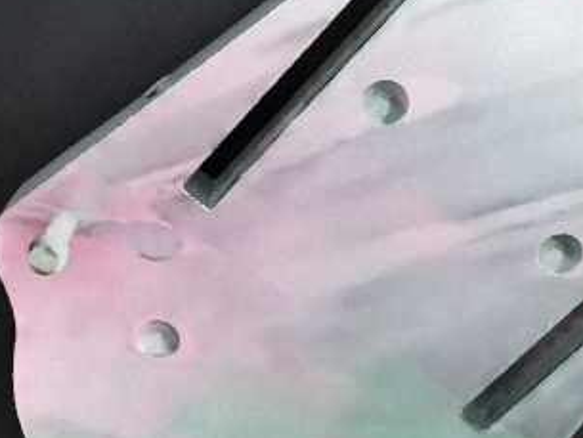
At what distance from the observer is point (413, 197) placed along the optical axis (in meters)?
0.26

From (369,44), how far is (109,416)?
0.461 ft

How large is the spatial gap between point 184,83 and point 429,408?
4.97 inches

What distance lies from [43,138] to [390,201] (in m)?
0.11

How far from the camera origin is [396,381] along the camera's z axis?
0.947 feet

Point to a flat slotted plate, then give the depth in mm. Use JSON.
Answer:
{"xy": [194, 335], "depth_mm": 281}

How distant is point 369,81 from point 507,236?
0.202 feet

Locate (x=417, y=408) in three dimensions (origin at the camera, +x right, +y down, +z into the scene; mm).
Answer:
(39, 58, 292)

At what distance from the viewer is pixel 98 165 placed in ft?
0.85

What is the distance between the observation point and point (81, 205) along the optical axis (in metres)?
0.26

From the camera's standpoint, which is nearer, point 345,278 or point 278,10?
point 278,10

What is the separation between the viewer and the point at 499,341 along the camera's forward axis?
0.28m

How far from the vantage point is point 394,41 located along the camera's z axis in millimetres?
246

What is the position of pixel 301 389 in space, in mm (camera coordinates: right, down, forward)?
(3, 52, 289)

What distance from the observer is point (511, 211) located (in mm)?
266

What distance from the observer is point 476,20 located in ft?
0.80
